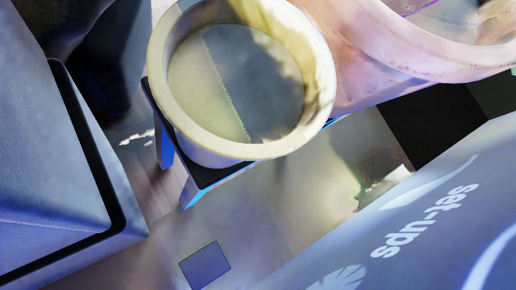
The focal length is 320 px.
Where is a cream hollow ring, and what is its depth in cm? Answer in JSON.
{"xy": [269, 54], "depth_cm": 25.0}
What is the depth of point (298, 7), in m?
0.24
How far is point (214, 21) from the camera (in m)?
0.24
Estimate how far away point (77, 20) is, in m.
0.31
